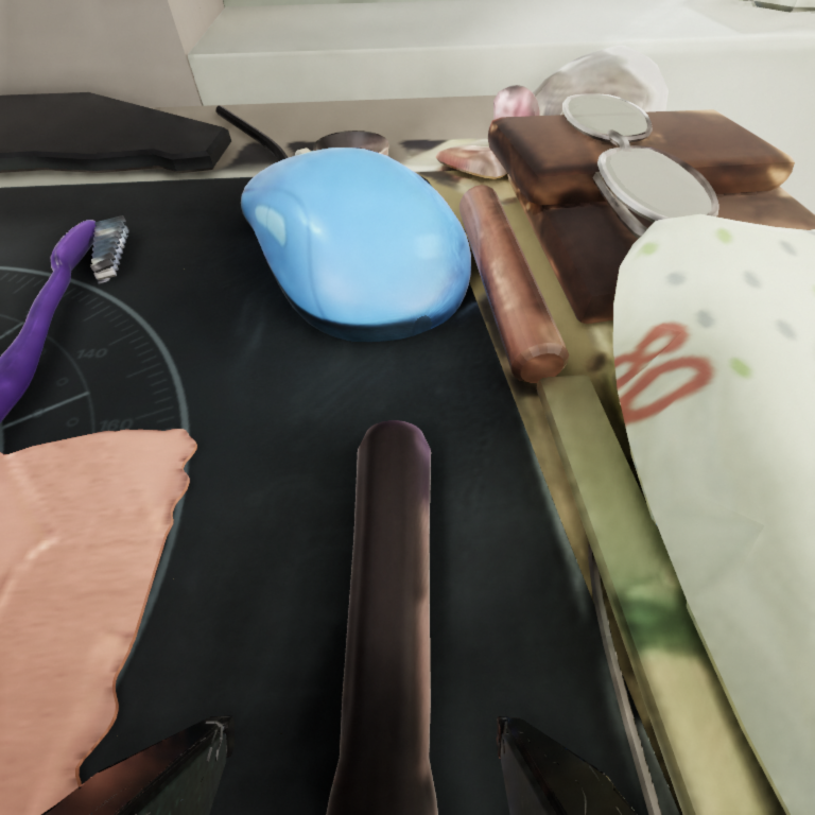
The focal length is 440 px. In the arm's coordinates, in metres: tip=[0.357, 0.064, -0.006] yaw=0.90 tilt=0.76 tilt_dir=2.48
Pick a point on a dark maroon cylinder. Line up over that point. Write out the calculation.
Dark maroon cylinder: at (396, 497)
Where the gripper would land: (368, 732)
Gap right in the picture ≈ 0.004 m
Gap up in the picture ≈ 0.043 m
Picture right, in the arm's axes = (cos(yaw), sin(yaw)) = (cos(0.90), sin(0.90)) = (0.622, 0.783)
Picture up, in the arm's axes = (-sin(yaw), cos(yaw)) = (-0.783, 0.622)
Move = gap right × picture right + gap up × picture up = 0.004 × (0.622, 0.783) + 0.043 × (-0.783, 0.622) = (-0.031, 0.030) m
Goal = tip + move = (0.357, 0.064) + (-0.031, 0.030) = (0.326, 0.094) m
Length of the move = √((-0.031)² + 0.030²) = 0.043 m
Already lined up (within 0.02 m)? 0.043 ≥ 0.02, so no
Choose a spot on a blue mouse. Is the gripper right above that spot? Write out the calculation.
Blue mouse: at (375, 260)
Where the gripper would land: (368, 732)
Gap right in the picture ≈ -0.005 m
Gap up in the picture ≈ 0.127 m
Picture right, in the arm's axes = (cos(yaw), sin(yaw)) = (cos(0.90), sin(0.90)) = (0.622, 0.783)
Picture up, in the arm's axes = (-sin(yaw), cos(yaw)) = (-0.783, 0.622)
Move = gap right × picture right + gap up × picture up = -0.005 × (0.622, 0.783) + 0.127 × (-0.783, 0.622) = (-0.103, 0.075) m
Goal = tip + move = (0.357, 0.064) + (-0.103, 0.075) = (0.254, 0.139) m
Length of the move = √((-0.103)² + 0.075²) = 0.127 m
Lined up (within 0.02 m)? 0.127 ≥ 0.02, so no
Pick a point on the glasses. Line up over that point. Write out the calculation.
Glasses: at (623, 172)
Where the gripper would land: (368, 732)
Gap right in the picture ≈ 0.085 m
Gap up in the picture ≈ 0.165 m
Picture right, in the arm's axes = (cos(yaw), sin(yaw)) = (cos(0.90), sin(0.90)) = (0.622, 0.783)
Picture up, in the arm's axes = (-sin(yaw), cos(yaw)) = (-0.783, 0.622)
Move = gap right × picture right + gap up × picture up = 0.085 × (0.622, 0.783) + 0.165 × (-0.783, 0.622) = (-0.076, 0.169) m
Goal = tip + move = (0.357, 0.064) + (-0.076, 0.169) = (0.281, 0.233) m
Length of the move = √((-0.076)² + 0.169²) = 0.185 m
Already lined up (within 0.02 m)? 0.185 ≥ 0.02, so no
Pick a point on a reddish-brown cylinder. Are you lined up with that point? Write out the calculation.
Reddish-brown cylinder: at (477, 220)
Where the gripper would land: (368, 732)
Gap right in the picture ≈ 0.034 m
Gap up in the picture ≈ 0.168 m
Picture right, in the arm's axes = (cos(yaw), sin(yaw)) = (cos(0.90), sin(0.90)) = (0.622, 0.783)
Picture up, in the arm's axes = (-sin(yaw), cos(yaw)) = (-0.783, 0.622)
Move = gap right × picture right + gap up × picture up = 0.034 × (0.622, 0.783) + 0.168 × (-0.783, 0.622) = (-0.110, 0.131) m
Goal = tip + move = (0.357, 0.064) + (-0.110, 0.131) = (0.247, 0.195) m
Length of the move = √((-0.110)² + 0.131²) = 0.171 m
Lined up (within 0.02 m)? 0.171 ≥ 0.02, so no
